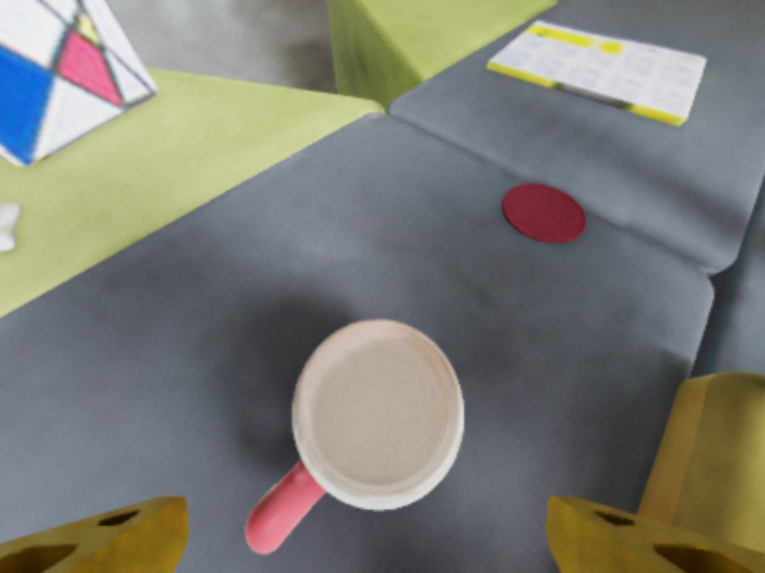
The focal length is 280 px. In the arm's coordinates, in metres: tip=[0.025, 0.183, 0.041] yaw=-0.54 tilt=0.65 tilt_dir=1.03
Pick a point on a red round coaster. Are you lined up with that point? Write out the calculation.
Red round coaster: at (539, 209)
Where the gripper would land if lowered straight down: (369, 492)
Offset right in the picture ≈ 0.189 m
Offset up in the picture ≈ 0.246 m
Picture right, in the arm's axes = (cos(yaw), sin(yaw)) = (cos(-0.54), sin(-0.54)) = (0.858, -0.514)
Picture up, in the arm's axes = (-sin(yaw), cos(yaw)) = (0.514, 0.858)
Move = offset right × picture right + offset up × picture up = 0.189 × (0.858, -0.514) + 0.246 × (0.514, 0.858) = (0.289, 0.114) m
Target = tip + move = (0.025, 0.183) + (0.289, 0.114) = (0.314, 0.297) m
Distance to move = √(0.289² + 0.114²) = 0.311 m
Lined up (within 0.02 m)? 0.311 ≥ 0.02, so no
